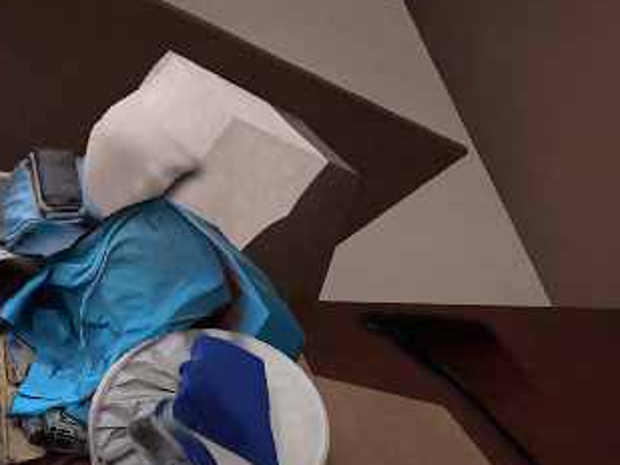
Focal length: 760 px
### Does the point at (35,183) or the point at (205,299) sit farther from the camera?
the point at (35,183)

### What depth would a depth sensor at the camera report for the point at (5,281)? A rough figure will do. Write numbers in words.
one hundred twelve centimetres

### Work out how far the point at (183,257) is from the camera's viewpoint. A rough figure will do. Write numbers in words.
one hundred three centimetres

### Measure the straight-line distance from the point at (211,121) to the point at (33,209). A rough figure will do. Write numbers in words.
thirty-two centimetres

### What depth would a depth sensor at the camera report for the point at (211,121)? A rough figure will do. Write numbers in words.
one hundred eleven centimetres

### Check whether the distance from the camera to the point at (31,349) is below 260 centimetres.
yes

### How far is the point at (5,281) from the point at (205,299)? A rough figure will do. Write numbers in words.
thirty-seven centimetres

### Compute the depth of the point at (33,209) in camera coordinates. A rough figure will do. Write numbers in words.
one hundred sixteen centimetres

